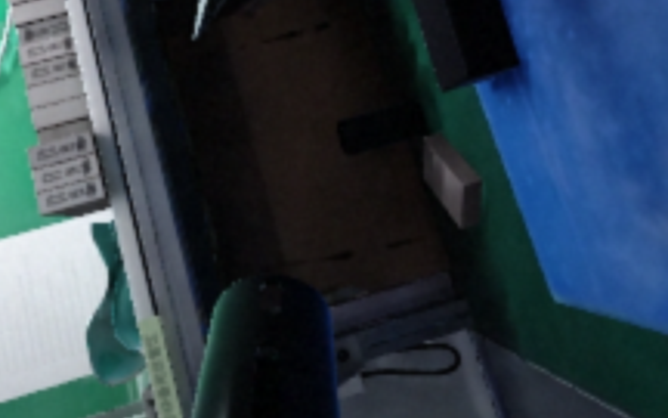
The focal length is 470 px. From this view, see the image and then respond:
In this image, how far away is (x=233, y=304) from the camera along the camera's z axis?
19.3cm

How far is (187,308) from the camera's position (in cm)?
49.1

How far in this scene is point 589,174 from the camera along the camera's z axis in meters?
0.363

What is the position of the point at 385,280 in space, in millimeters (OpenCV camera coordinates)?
(66, 92, 739)

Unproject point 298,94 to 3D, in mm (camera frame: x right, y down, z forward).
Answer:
(-64, -193, 740)

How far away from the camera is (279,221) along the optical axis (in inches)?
28.86

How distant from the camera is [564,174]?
0.391 metres

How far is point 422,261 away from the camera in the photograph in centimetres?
74.3

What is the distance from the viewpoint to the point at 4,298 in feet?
2.126

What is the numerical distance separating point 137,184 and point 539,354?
18.16 inches

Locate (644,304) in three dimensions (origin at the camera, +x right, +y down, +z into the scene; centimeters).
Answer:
(20.7, 5.8, 36.1)

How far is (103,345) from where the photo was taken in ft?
1.833

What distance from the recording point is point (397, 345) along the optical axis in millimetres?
714
